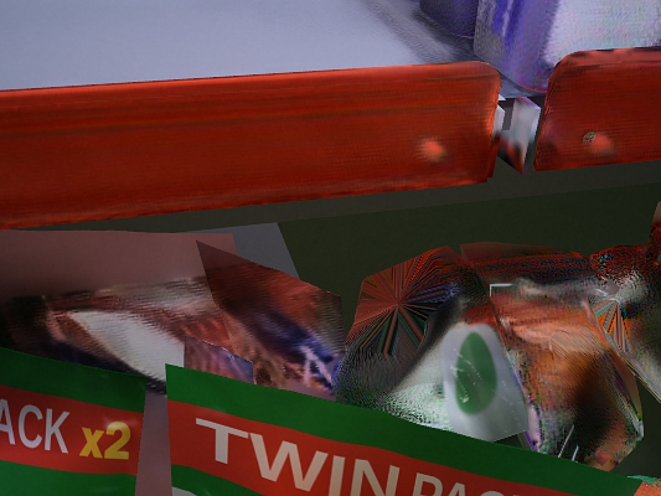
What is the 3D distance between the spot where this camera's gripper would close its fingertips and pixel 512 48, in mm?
290

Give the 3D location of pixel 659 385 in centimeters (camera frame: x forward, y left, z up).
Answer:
(42.5, -17.5, -7.3)

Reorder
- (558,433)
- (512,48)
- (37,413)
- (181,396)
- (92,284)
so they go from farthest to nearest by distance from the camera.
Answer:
(558,433)
(92,284)
(37,413)
(512,48)
(181,396)

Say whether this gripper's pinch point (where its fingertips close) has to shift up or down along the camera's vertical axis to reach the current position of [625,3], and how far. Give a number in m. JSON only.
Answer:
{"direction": "up", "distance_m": 0.103}

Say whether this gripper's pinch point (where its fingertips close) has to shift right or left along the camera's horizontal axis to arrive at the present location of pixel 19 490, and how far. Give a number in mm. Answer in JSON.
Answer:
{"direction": "left", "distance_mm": 143}

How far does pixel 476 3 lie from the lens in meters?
0.389

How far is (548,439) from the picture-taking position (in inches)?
19.35

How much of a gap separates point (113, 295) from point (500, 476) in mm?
218

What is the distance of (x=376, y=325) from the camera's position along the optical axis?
0.480m

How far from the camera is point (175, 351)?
17.57 inches

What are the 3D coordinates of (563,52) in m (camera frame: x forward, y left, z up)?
(0.326, -0.095, 0.080)

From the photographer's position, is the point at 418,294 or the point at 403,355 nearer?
the point at 403,355

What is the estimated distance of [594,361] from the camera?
0.474m

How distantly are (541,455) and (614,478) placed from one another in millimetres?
41

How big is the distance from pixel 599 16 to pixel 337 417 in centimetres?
19.3

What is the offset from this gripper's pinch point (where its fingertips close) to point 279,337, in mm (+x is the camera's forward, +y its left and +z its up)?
(367, 23, -47)

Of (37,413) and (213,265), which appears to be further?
(213,265)

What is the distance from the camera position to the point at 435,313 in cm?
49.6

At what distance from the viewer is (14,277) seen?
16.02 inches

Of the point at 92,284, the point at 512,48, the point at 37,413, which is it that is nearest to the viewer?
the point at 512,48

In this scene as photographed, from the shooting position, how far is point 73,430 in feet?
1.202

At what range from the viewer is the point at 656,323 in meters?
0.479

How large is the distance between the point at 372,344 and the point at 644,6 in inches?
9.00

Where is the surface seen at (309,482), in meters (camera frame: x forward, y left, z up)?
(0.327, 0.009, -0.097)

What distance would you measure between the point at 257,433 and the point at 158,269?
0.450 feet

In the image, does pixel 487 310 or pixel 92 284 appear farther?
pixel 487 310

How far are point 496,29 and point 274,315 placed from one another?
0.190m
